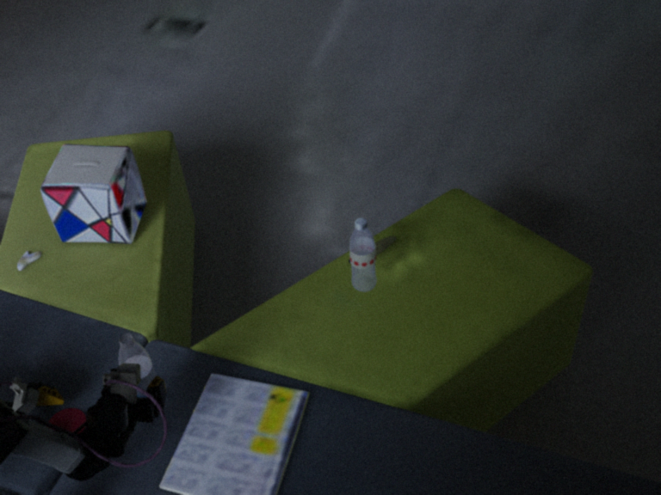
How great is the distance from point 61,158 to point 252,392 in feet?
2.896

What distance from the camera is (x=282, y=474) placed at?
1.619 m

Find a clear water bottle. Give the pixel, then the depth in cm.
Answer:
(364,245), 186.8 cm

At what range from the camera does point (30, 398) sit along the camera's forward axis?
5.396 feet

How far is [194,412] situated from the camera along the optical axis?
1.741 metres

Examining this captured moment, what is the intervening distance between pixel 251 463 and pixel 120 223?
813 mm

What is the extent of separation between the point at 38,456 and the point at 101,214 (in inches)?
34.50

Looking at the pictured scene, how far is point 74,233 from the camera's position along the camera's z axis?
2158 mm

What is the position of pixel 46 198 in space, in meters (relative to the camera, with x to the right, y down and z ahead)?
(-0.761, -0.131, 2.070)

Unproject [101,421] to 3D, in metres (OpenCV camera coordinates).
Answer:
(-0.427, 0.326, 1.442)

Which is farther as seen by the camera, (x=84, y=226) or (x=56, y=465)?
(x=84, y=226)

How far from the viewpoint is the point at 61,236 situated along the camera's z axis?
2172 millimetres

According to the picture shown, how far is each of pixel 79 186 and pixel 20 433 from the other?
36.25 inches

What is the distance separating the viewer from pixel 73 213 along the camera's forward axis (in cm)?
210.3

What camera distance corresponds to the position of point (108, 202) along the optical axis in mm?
2056

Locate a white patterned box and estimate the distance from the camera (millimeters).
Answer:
(90, 178), 2055 millimeters

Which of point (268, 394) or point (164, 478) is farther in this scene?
point (268, 394)

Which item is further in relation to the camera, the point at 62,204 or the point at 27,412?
the point at 62,204

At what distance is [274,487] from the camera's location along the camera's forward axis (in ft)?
5.237
